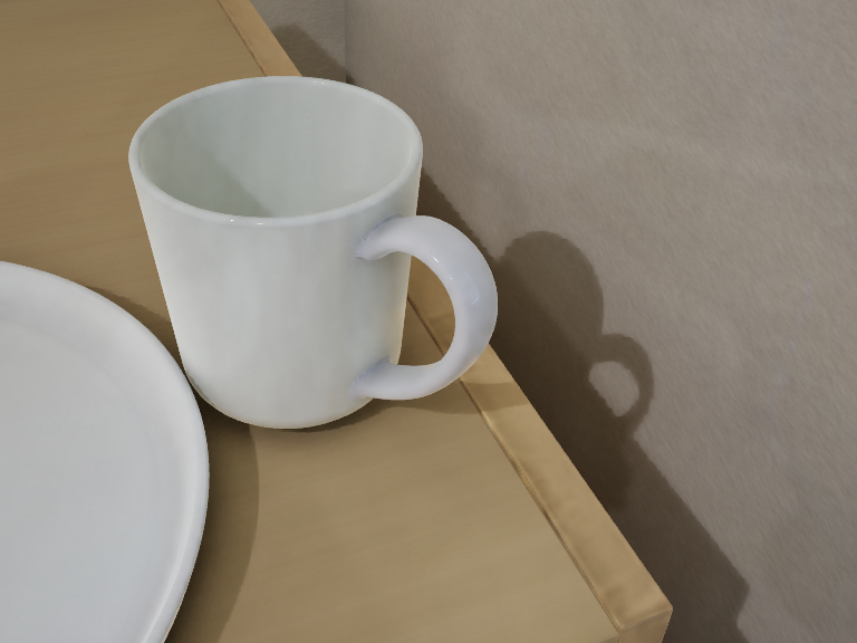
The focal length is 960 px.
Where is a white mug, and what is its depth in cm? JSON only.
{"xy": [306, 295], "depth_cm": 28.8}
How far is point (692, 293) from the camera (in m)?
0.42
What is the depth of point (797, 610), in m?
0.40
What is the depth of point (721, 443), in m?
0.43
